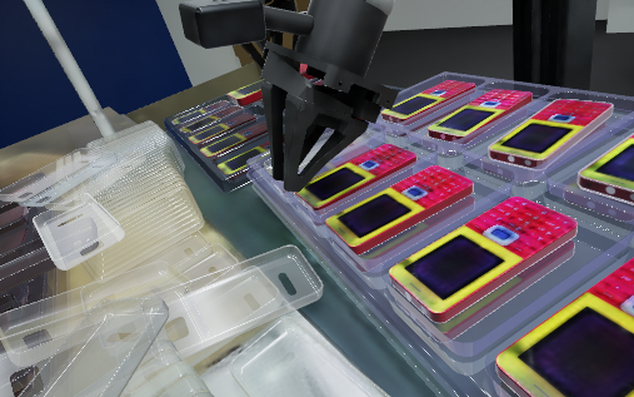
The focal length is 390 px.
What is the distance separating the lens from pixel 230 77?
1.542 meters

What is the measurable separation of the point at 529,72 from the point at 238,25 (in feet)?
2.405

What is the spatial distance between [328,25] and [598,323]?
0.765 feet

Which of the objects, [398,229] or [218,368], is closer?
[218,368]

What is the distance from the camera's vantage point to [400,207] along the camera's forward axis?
32.5 centimetres

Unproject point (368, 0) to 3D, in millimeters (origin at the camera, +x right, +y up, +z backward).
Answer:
(36, 137, -274)

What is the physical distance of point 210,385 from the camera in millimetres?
265

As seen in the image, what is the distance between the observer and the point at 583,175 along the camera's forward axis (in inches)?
11.63

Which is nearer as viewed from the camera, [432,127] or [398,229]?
[398,229]

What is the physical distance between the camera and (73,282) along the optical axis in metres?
0.425

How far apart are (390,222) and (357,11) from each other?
0.154 metres

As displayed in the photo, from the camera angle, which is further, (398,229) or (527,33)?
(527,33)

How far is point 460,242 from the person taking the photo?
27.1cm

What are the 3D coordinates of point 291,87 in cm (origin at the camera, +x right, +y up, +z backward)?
(-1.7, 7.8, -27.6)

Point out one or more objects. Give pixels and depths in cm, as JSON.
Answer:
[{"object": "clear case", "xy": [216, 307], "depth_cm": 29.1}]

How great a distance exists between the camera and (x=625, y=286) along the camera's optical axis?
210 millimetres

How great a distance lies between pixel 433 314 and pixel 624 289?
3.89 inches

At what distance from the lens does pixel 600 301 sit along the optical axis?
207 millimetres
